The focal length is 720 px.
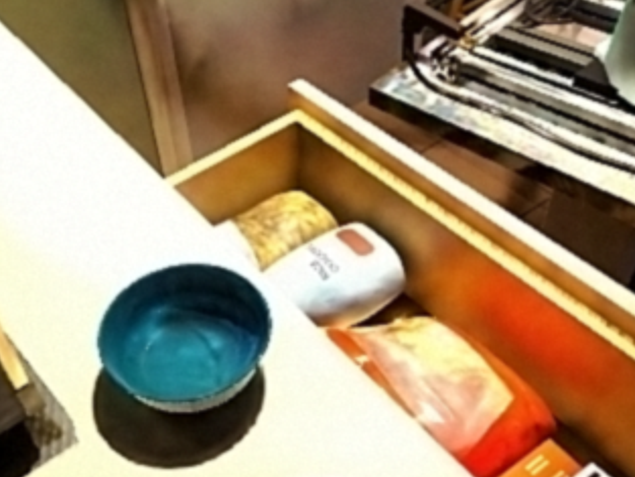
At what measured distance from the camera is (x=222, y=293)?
52.0 centimetres

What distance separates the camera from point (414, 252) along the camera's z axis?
76.1 cm

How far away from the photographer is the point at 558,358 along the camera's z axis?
0.661 meters

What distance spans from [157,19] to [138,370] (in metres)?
1.327

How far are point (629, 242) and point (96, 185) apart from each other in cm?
61.7

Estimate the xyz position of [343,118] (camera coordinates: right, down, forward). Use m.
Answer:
(0.025, -0.125, 0.782)

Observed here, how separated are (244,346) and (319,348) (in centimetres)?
5.3

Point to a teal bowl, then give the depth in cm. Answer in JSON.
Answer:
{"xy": [201, 325], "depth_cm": 52.0}

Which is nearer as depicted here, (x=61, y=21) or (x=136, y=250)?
(x=136, y=250)

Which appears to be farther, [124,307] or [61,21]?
[61,21]

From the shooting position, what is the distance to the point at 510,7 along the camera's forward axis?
1.070 m

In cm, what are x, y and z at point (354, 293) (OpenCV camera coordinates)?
(3.4, 5.5, 73.1)

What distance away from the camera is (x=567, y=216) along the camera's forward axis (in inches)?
36.76

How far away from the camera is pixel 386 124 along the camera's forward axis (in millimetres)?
2234

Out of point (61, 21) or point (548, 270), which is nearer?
point (548, 270)

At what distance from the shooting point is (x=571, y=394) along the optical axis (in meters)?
0.672

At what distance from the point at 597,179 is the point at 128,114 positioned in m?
1.191

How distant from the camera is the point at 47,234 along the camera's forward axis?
59.8 cm
